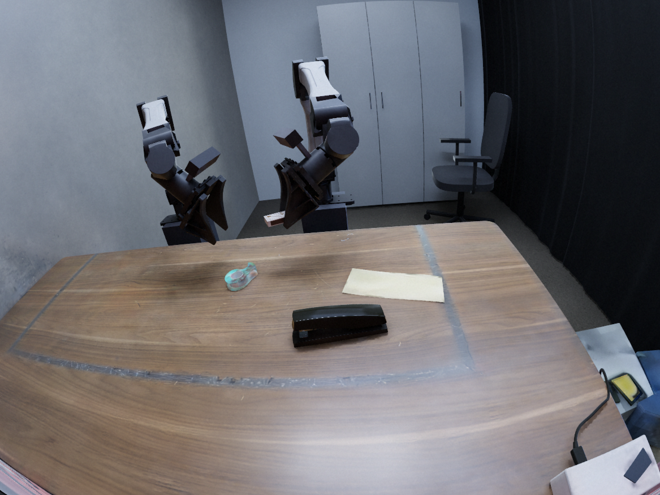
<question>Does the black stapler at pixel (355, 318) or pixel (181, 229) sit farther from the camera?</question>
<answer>pixel (181, 229)</answer>
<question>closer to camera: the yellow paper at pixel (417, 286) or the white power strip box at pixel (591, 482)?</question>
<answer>white power strip box</answer>
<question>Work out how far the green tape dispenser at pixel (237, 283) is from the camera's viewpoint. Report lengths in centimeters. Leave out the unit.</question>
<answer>64</answer>
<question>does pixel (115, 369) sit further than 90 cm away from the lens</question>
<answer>No.</answer>
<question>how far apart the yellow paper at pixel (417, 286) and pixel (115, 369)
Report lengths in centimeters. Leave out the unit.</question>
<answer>60</answer>
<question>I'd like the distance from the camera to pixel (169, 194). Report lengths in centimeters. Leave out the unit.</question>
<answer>95</answer>
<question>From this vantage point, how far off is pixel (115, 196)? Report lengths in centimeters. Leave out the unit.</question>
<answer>126</answer>
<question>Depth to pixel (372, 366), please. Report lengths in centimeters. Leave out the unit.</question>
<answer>45</answer>
